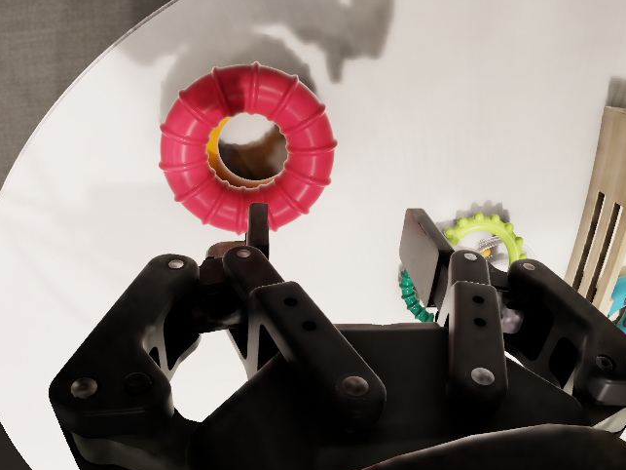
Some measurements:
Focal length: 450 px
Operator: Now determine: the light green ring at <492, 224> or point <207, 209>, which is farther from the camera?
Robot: the light green ring at <492, 224>
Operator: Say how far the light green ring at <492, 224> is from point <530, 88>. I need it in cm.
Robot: 9.7 cm
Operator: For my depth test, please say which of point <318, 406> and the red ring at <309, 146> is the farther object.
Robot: the red ring at <309, 146>
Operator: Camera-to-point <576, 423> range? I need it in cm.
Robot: 7.7 cm
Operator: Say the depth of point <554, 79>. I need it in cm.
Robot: 27.3 cm
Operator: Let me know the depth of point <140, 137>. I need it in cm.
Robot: 26.1 cm
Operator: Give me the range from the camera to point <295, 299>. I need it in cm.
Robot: 9.9 cm
